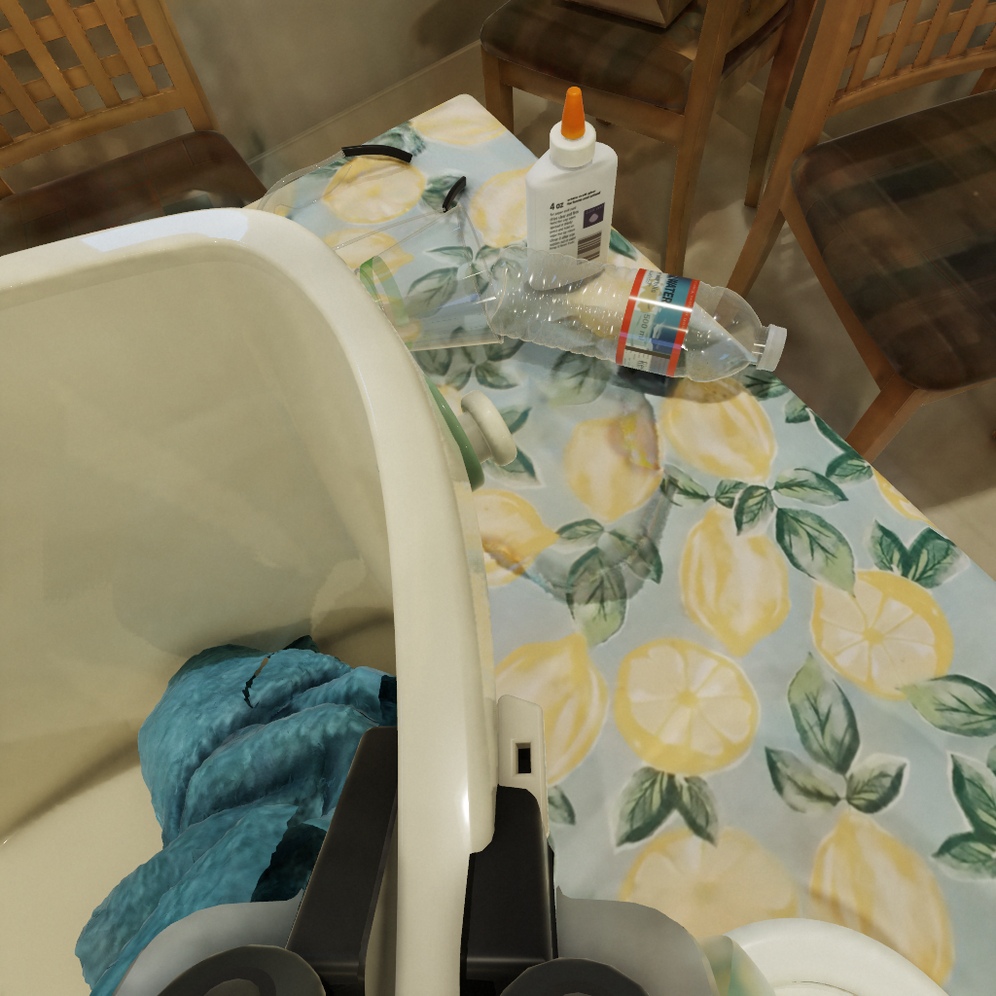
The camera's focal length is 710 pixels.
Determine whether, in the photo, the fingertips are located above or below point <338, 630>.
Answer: Below.
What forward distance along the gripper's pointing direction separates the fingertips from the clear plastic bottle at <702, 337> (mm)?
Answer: Around 372 millimeters.
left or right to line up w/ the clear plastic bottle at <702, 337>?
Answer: Right.
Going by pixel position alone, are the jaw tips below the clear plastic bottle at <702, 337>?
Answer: Yes.
